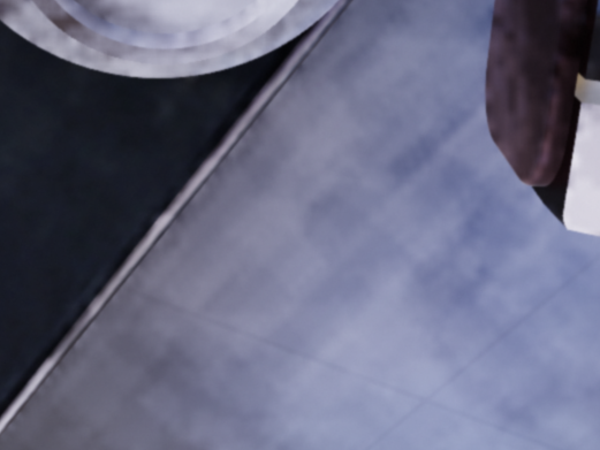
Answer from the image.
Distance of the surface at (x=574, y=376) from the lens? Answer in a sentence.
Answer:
The surface at (x=574, y=376) appears at a camera distance of 5.5 ft.
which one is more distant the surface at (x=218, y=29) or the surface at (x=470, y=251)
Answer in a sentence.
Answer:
Measured from the camera, the farther of the surface at (x=218, y=29) and the surface at (x=470, y=251) is the surface at (x=470, y=251).
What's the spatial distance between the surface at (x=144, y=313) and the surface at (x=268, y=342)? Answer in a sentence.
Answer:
The surface at (x=268, y=342) lies at a distance from the surface at (x=144, y=313) of about 0.6 ft.
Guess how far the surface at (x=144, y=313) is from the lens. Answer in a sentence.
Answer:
The camera sees the surface at (x=144, y=313) at a depth of 4.8 ft.
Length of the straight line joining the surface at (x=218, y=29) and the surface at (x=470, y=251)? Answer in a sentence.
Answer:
Between the surface at (x=218, y=29) and the surface at (x=470, y=251), the distance is 4.3 ft.
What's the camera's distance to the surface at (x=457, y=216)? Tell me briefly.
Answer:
The surface at (x=457, y=216) sits 4.6 ft from the camera.
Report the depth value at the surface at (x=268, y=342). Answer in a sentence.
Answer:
The estimated depth of the surface at (x=268, y=342) from the camera is 5.0 ft.
